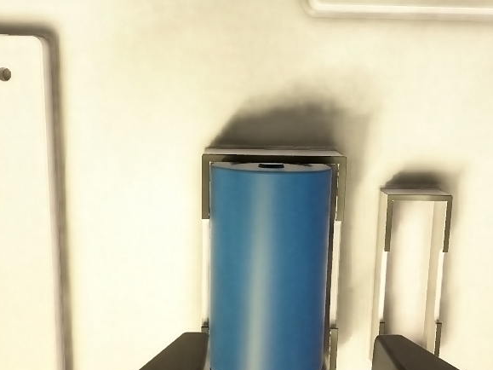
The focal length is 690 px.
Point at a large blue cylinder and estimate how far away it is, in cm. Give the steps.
Location: (251, 303)
Endpoints: (209, 273), (326, 275)
Apparent size = √((326 − 209)² + (275 − 273)²) = 117 px
Physical size ≈ 3.2 cm
Distance from the camera = focal length × physical size / apparent size = 690 × 3.2 / 117 = 18.9 cm
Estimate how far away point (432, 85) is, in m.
0.199
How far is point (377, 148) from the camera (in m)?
0.202
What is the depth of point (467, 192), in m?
0.206
